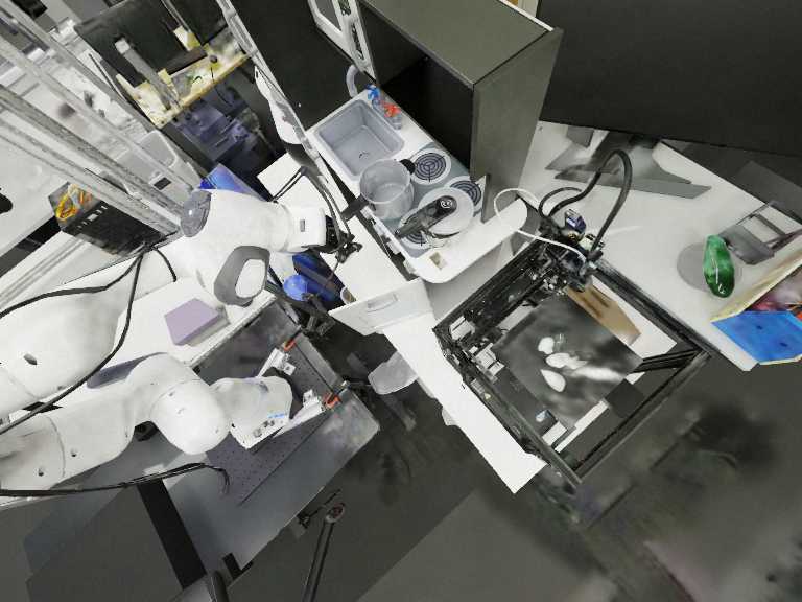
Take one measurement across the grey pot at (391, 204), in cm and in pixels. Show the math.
Actual size ≈ 13.8 cm
Opposite edges: (378, 160), (378, 218)
Apparent size = 218 − 160 = 58 px
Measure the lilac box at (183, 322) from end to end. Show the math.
Actual size ≈ 23.1 cm
Opposite edges: (169, 333), (209, 305)
Apparent size = √((209 − 169)² + (333 − 305)²) = 49 px
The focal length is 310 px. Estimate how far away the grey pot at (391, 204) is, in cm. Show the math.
Depth = focal length × actual size / apparent size = 310 × 13.8 / 58 = 73.8 cm
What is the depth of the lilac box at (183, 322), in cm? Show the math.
Depth = focal length × actual size / apparent size = 310 × 23.1 / 49 = 146.1 cm
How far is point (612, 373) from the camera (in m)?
0.67
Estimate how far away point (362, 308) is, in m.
0.90
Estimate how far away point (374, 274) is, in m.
1.33
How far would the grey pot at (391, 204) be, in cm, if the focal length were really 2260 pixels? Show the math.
Depth = focal length × actual size / apparent size = 2260 × 13.8 / 58 = 537.7 cm
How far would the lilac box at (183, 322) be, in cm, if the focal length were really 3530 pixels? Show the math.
Depth = focal length × actual size / apparent size = 3530 × 23.1 / 49 = 1664.1 cm
